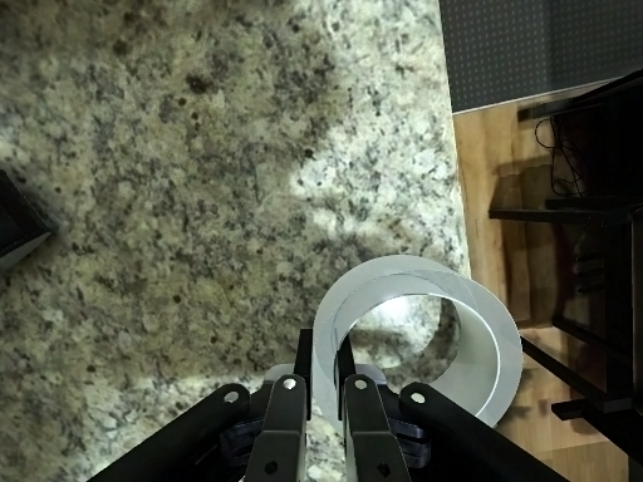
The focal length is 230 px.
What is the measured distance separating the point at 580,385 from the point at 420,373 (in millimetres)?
1002

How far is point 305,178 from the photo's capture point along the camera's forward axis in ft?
0.43

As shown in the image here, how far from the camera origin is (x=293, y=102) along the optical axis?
124 mm

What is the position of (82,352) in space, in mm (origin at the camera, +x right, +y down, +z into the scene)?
(-150, 70, 146)

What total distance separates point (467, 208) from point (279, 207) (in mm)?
1063

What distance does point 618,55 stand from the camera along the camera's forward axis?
888 mm

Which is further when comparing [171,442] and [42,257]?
[42,257]

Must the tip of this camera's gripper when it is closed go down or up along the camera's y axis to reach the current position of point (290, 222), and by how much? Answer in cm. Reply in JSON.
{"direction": "up", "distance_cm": 6.8}

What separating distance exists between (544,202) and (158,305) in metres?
1.33

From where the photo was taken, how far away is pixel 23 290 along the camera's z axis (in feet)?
0.46

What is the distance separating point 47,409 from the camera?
15.2 cm

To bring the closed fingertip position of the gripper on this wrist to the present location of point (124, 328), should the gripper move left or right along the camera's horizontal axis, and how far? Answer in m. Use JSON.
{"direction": "left", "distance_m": 0.122}

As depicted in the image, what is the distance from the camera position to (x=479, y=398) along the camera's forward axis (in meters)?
0.12

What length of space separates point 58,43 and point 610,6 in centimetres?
161.0

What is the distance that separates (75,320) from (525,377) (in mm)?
1571

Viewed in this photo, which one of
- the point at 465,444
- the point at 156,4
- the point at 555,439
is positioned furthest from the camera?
the point at 555,439

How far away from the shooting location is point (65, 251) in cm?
13.6

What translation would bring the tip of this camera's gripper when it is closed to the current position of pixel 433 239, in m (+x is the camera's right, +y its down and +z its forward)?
(0.063, -0.059, 0.005)

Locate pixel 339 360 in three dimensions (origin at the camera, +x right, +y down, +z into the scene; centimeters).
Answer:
(0.8, 5.1, 10.0)

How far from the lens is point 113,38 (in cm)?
12.0

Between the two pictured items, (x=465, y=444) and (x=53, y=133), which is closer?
(x=465, y=444)

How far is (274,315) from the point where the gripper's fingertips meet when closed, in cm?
3.5

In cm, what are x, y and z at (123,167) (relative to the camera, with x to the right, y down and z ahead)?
(-10.9, -4.1, 12.9)

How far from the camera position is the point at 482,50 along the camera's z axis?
0.89 m

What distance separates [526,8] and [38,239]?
1457mm

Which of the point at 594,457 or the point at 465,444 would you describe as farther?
the point at 594,457

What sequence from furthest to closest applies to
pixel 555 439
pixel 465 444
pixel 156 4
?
1. pixel 555 439
2. pixel 156 4
3. pixel 465 444
